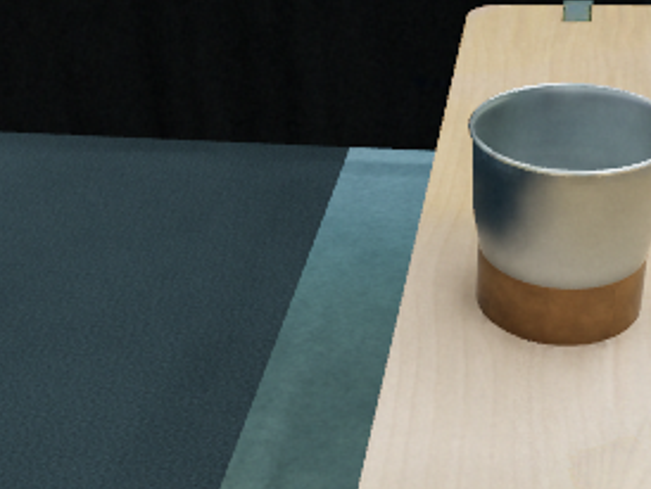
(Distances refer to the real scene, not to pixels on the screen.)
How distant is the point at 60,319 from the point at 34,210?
1.145 ft

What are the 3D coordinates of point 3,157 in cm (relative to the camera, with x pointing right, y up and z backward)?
(-62.3, 16.8, -189.4)

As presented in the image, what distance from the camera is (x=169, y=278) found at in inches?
59.33

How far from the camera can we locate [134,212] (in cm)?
168.6

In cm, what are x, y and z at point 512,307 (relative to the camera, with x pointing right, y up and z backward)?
(7.5, -2.5, -39.7)

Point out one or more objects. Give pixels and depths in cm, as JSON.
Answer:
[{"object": "silver steel cup", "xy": [564, 245], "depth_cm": 36.8}]

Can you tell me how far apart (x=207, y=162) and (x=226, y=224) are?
232mm

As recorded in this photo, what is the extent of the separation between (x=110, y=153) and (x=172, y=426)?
802 mm

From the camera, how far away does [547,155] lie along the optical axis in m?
0.43

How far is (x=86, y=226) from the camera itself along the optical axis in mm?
1655

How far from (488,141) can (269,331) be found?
0.99 metres

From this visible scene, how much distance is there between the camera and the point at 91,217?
5.515ft

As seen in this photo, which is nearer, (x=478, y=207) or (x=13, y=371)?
(x=478, y=207)

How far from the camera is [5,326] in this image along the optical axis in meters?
1.43

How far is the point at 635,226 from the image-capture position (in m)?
0.37

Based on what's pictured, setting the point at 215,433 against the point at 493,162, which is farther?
the point at 215,433

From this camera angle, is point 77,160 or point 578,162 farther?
point 77,160

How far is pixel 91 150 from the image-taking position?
1.90m
